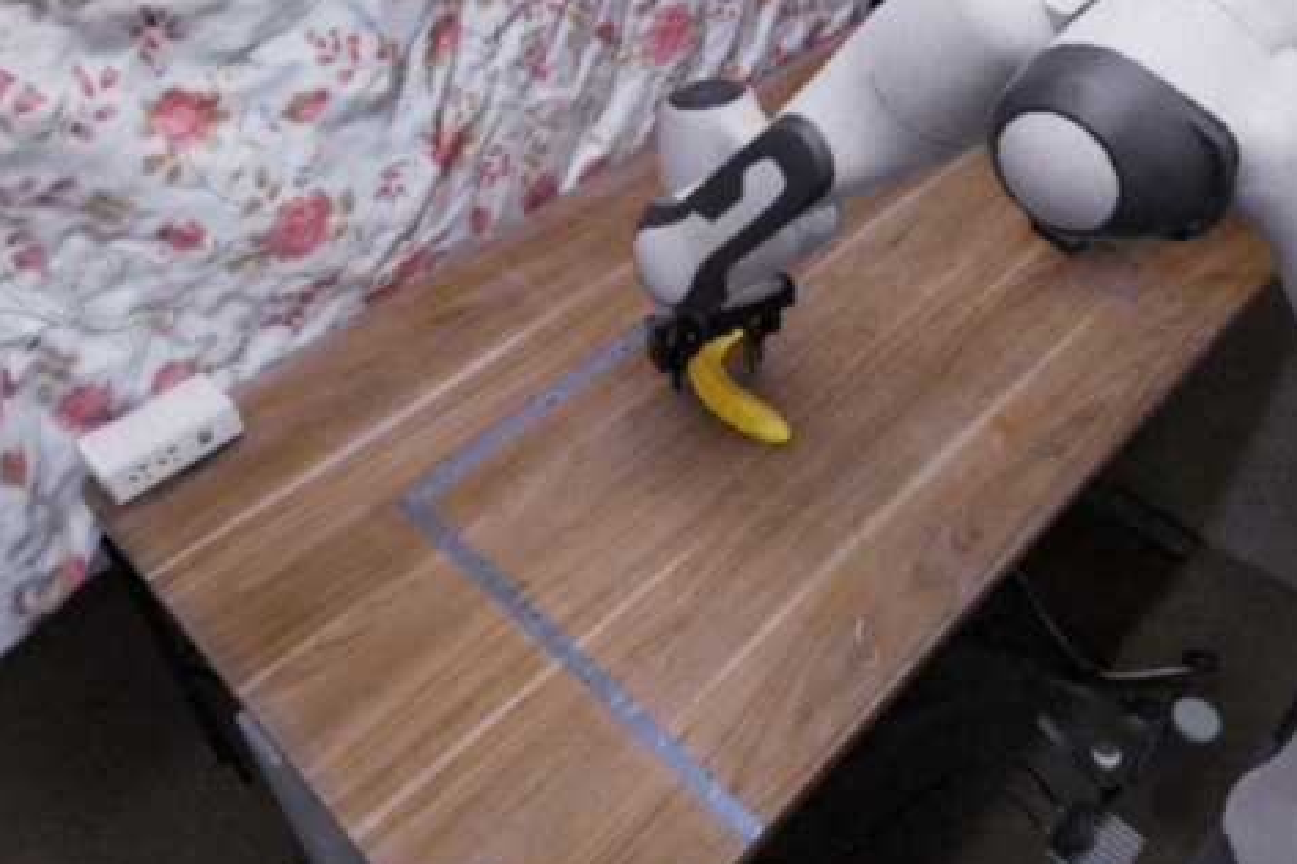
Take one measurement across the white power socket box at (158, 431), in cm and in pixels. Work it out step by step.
Actual span ~ 8.2 cm
Edges: (142, 404), (182, 471)
Span in pixels = sqrt((182 - 142)**2 + (471 - 404)**2) = 78 px
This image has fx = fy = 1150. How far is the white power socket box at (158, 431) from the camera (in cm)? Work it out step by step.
Depth = focal length * actual span / span in pixels = 1150 * 8.2 / 78 = 120.9 cm
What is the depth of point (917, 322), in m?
1.288
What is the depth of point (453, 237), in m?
1.396
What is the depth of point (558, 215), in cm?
147.6
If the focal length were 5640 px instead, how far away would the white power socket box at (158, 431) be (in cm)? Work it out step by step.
Depth = focal length * actual span / span in pixels = 5640 * 8.2 / 78 = 592.9 cm
